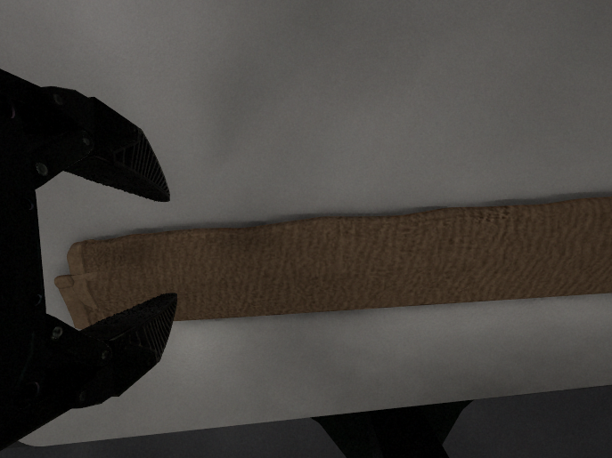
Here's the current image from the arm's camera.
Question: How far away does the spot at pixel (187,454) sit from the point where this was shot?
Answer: 44.7 inches

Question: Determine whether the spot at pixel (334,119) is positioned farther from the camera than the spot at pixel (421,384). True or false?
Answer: false

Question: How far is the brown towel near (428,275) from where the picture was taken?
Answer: 9.1 inches

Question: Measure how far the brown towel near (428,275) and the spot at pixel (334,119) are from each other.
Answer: 6.0 inches

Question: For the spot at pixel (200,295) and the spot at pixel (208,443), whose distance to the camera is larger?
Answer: the spot at pixel (208,443)

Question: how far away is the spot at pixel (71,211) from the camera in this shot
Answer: 8.8 inches

